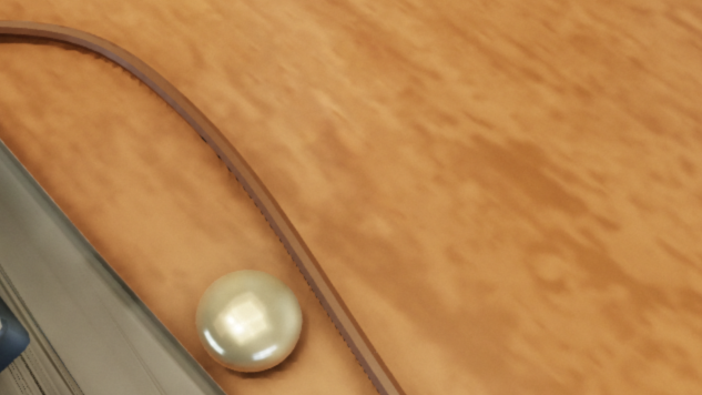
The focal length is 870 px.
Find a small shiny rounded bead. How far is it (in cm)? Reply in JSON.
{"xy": [266, 324], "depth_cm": 13.4}
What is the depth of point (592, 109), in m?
0.168
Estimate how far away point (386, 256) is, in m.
0.150
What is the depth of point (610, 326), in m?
0.142
